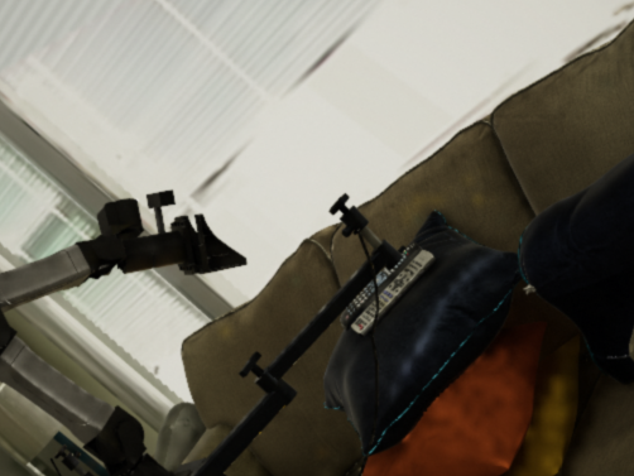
(1) Does the gap between the lens and the grey remote located at (385, 298) exceed 1 m?
Solution: Yes
(2) Tell me how far into the scene pixel (155, 469) sits, measured from the camera. A rough figure will do.
Solution: Around 2.2 m
(3) please estimate depth for pixel (257, 443)
A rough figure will do.
Solution: Around 3.3 m
(4) distance from camera to pixel (498, 307)? A rough figure will do.
Solution: Around 2.4 m
(5) Which has the lower depth value, pixel (73, 418) or pixel (397, 235)?
Solution: Pixel (73, 418)
(6) Check: pixel (234, 320) nearer than 2 m to camera?
Solution: No
(7) how far away is pixel (240, 351) from the camera in this shot
A rough figure will do.
Solution: Around 3.3 m
